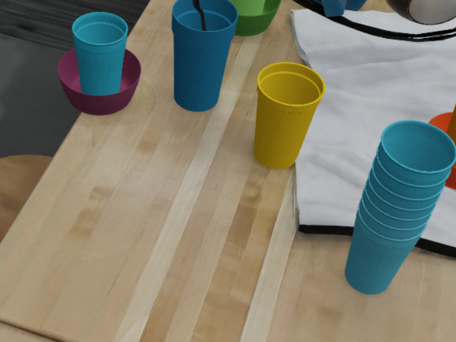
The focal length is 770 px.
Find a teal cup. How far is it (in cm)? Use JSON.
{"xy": [427, 165], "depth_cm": 81.2}
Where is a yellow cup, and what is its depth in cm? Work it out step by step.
Location: (279, 85)
Opposite edges: (286, 167), (292, 62)
Apparent span = √((292 - 286)² + (167 - 62)²) = 105 px
True span ≈ 14.1 cm
Depth = focal length × true span / apparent span = 770 × 14.1 / 105 = 103.4 cm
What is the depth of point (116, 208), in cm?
98.3
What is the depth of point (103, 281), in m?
0.905
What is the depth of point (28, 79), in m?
2.732
